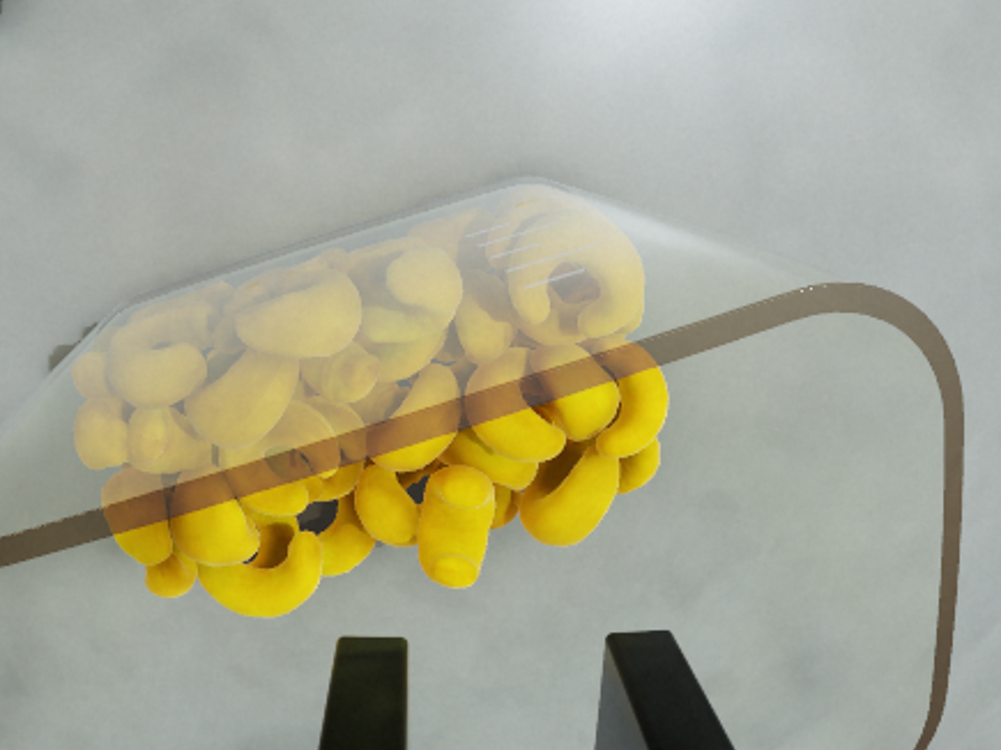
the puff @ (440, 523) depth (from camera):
22.6 cm
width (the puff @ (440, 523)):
1.9 cm
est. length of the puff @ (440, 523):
3.1 cm
